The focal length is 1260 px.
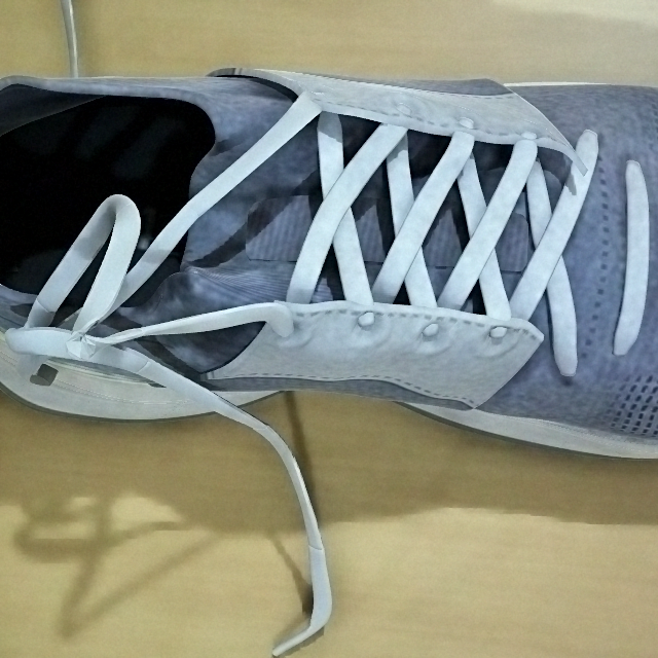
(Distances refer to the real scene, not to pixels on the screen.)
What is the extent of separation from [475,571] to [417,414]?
0.05m

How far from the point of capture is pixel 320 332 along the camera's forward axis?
276 mm

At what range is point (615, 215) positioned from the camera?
0.30 metres

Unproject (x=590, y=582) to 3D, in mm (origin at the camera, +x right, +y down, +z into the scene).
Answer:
(74, 72, 357)

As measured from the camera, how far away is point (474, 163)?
295 mm

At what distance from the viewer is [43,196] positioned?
1.143 feet

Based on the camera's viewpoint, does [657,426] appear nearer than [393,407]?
Yes

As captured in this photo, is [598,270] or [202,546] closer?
[598,270]

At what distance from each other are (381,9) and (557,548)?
0.554ft

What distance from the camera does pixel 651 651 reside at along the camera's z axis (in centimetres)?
35.3

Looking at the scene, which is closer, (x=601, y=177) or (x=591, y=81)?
(x=601, y=177)

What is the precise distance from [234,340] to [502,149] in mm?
78

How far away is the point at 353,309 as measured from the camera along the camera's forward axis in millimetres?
274

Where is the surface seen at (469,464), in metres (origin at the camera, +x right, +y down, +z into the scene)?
(0.041, 0.039, 0.365)

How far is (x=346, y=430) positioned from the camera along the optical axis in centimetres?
36.9

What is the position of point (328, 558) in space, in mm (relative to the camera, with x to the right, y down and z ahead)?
(0, 67, 365)

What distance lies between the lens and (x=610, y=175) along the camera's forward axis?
0.993 ft

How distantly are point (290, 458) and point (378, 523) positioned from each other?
0.172 ft

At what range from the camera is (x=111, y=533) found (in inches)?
14.69

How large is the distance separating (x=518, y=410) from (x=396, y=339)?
0.05 meters

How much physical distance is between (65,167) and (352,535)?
0.13m
